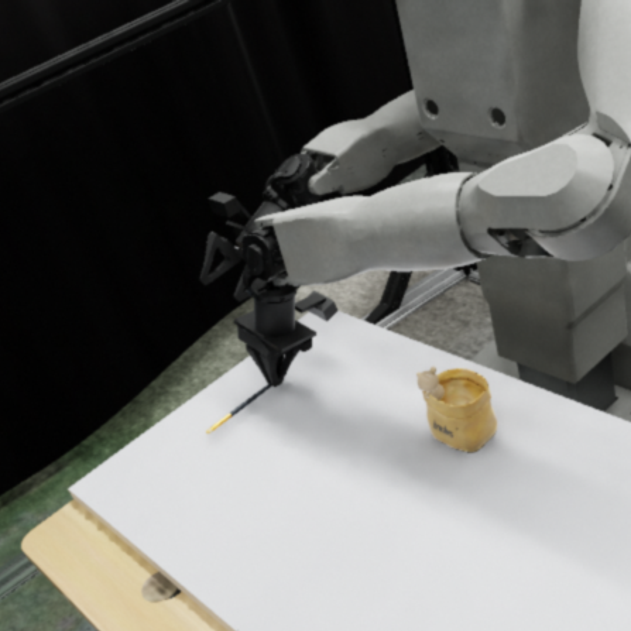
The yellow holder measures 3.4 in across.
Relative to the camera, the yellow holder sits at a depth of 44.6 in.
